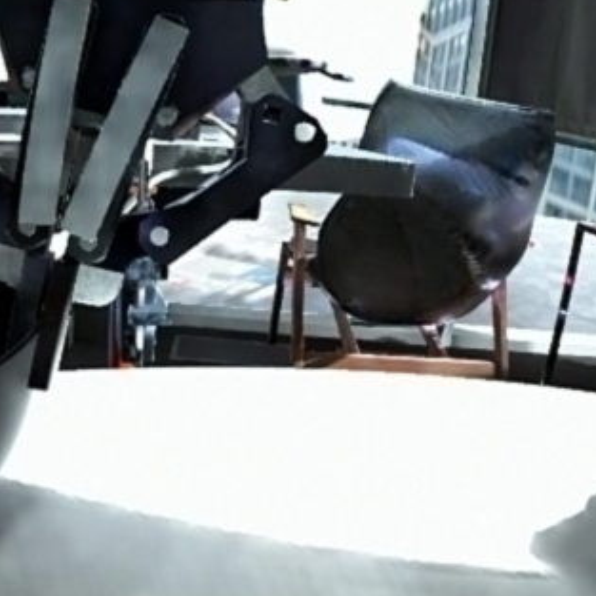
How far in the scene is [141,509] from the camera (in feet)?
0.682

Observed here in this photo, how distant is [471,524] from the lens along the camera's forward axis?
219 mm

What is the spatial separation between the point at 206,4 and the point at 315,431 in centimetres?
17.9

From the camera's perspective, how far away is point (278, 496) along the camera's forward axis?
0.226m

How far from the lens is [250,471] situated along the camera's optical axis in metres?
0.240

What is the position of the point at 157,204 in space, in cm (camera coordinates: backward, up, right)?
(-47.5, 6.9, -10.3)

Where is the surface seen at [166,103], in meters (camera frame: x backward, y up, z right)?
(-0.168, 0.052, -0.035)

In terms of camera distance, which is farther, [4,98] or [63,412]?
[4,98]

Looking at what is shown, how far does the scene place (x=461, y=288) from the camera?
6.394 ft

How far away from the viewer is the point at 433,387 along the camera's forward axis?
1.108 ft

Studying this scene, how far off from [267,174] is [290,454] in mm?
126

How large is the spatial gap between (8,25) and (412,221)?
64.66 inches

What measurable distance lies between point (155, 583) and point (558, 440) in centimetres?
20.1

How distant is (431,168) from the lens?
1641mm

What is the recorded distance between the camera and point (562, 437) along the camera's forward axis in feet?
0.962
